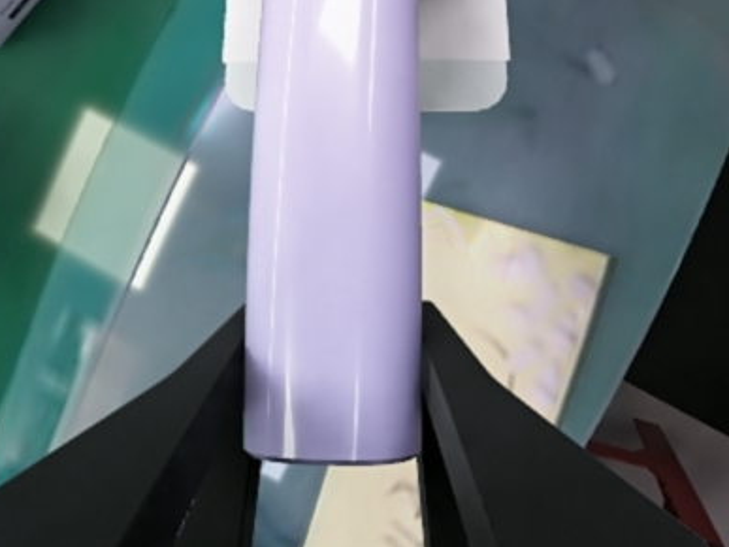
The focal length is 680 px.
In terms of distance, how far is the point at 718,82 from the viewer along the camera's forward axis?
12.37 inches

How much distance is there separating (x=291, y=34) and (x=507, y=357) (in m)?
0.258

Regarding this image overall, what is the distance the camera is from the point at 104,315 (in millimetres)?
334

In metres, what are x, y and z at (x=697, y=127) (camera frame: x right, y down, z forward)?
(0.175, -0.073, 0.317)

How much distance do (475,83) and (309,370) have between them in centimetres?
9.0

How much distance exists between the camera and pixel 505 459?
0.226 feet

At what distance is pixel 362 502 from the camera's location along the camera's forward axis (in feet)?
1.119

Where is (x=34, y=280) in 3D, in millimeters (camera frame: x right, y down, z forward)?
(-178, 6, 337)

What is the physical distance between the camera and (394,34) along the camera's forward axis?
0.101m

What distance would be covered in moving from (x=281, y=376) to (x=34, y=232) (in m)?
0.293

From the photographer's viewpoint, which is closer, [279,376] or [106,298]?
[279,376]

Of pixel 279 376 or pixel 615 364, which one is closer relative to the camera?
pixel 279 376

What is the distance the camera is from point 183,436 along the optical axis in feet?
0.241

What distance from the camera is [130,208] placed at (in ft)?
1.073

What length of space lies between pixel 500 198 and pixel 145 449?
0.275 m

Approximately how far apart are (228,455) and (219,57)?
10.00 inches

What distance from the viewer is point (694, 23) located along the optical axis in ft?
1.019

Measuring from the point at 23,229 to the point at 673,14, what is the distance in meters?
0.366

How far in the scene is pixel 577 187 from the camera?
1.058 ft

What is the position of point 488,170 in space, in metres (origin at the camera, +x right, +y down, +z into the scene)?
(0.061, -0.050, 0.322)
